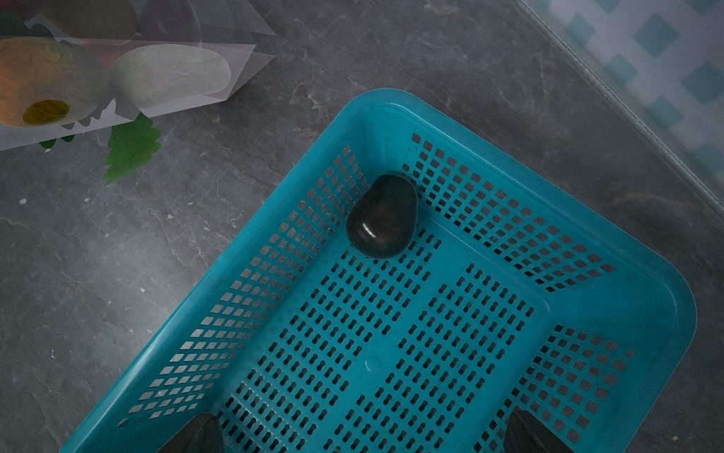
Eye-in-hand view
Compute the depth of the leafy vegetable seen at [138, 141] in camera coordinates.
I'd say 0.265m.
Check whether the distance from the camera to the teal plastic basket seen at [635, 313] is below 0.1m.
No.
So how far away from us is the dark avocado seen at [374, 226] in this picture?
0.280m or so.
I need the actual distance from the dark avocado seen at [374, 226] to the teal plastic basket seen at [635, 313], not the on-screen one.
Somewhere around 0.186m.
